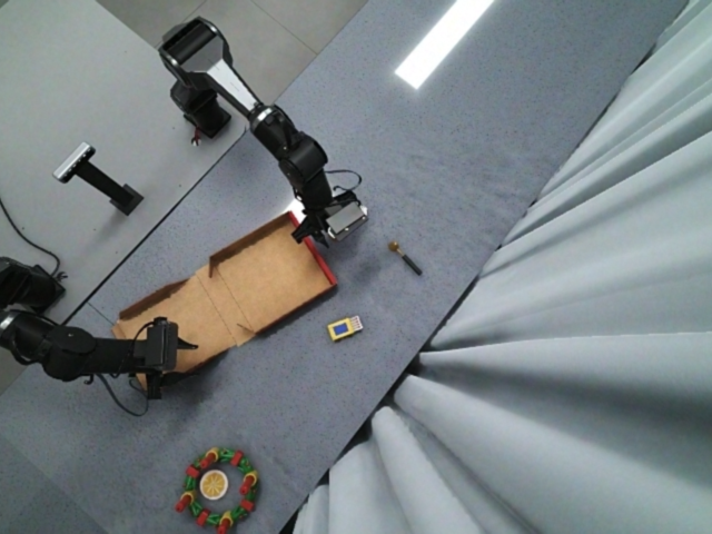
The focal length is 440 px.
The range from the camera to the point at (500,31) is 109 centimetres.
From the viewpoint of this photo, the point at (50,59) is 111 centimetres away.
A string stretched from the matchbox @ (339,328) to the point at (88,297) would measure 61 centimetres.
